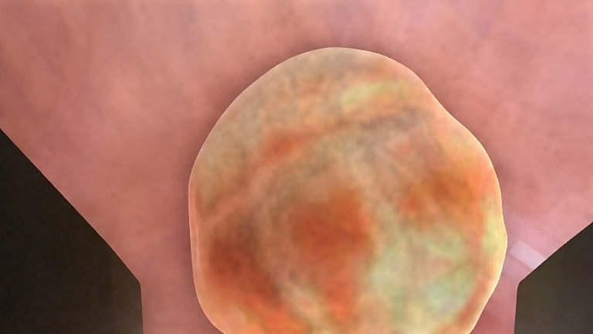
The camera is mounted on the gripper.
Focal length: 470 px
1. Compute the depth of point (150, 13) in camera coordinates.
~104 mm
2. Guess how far the light brown bread at (281, 178) is from the lens.
~94 mm
3. How far off is point (471, 173) from whoever took this picture?
~100 mm
4. how far point (183, 71) from the light brown bread at (281, 178)
~45 mm
5. Which is the more distant of point (527, 288) and point (183, 71)?
point (183, 71)
6. Quick one: depth of point (99, 139)?
~115 mm
7. Checking: how far is point (420, 87) from my camera right now?
~103 mm
